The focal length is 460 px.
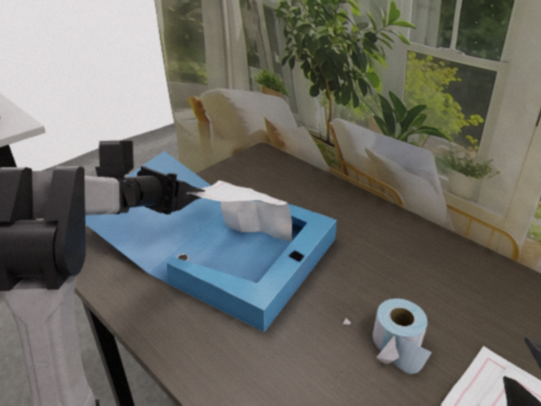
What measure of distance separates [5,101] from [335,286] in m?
1.54

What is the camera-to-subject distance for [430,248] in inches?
41.79

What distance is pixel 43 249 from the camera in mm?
483

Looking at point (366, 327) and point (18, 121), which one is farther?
point (18, 121)

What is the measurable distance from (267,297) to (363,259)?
0.906ft

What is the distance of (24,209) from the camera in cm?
52.5

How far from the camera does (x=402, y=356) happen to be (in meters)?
0.79

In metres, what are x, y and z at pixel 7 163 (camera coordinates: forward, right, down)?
(1.847, -1.048, -0.159)

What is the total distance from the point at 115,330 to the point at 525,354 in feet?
2.45

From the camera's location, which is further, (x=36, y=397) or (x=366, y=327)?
(x=366, y=327)

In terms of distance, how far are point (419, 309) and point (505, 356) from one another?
0.563 feet

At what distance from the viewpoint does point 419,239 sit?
3.572ft

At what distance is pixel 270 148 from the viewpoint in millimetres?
1451

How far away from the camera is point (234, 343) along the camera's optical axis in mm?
845

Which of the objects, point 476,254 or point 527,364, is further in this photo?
point 476,254

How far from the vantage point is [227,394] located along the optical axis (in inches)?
30.02

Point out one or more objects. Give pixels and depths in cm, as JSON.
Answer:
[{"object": "white document sheet", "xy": [270, 221], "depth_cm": 105.5}, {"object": "light blue label roll", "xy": [408, 345], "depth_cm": 77.9}]

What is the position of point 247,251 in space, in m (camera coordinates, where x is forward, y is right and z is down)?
(1.049, -0.052, 0.109)
